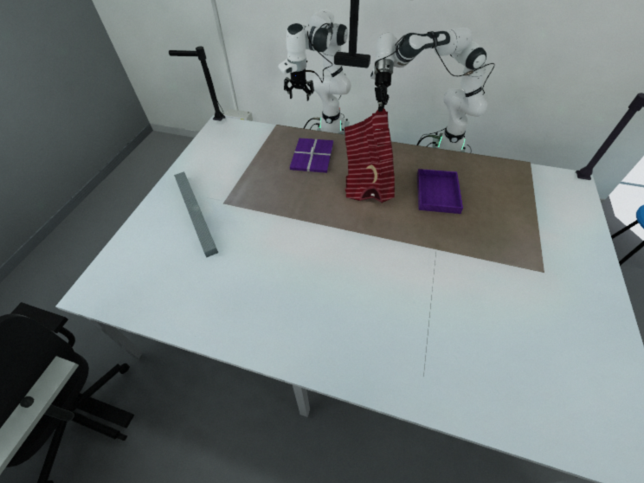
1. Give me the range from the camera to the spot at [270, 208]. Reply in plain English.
It's about 1.83 meters away.
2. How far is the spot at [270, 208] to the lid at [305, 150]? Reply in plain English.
Best guess: 0.51 meters.
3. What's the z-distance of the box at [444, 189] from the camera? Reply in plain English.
1.89 meters or so.
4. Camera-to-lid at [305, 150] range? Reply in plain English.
That's 2.10 meters.
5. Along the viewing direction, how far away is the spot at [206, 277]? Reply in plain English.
About 1.57 meters from the camera.
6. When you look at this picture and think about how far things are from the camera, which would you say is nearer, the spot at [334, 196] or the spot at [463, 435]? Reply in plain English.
the spot at [463, 435]
